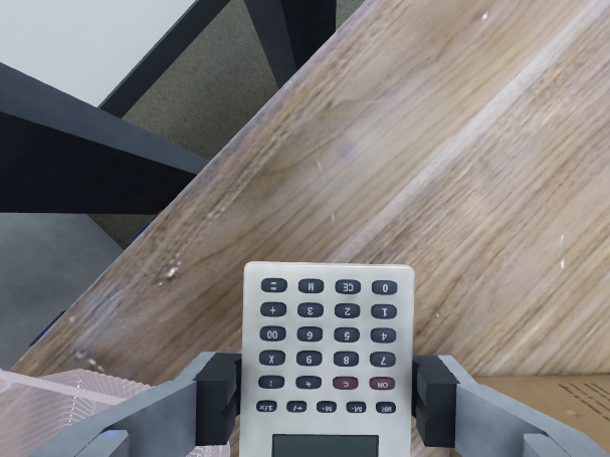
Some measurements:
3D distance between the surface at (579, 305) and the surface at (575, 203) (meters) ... 0.07
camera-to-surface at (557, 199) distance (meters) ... 0.15
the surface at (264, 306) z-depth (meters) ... 0.08
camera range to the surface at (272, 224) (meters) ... 0.17
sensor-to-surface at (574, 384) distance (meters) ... 0.14
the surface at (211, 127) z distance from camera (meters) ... 1.06
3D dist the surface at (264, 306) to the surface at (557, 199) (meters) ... 0.20
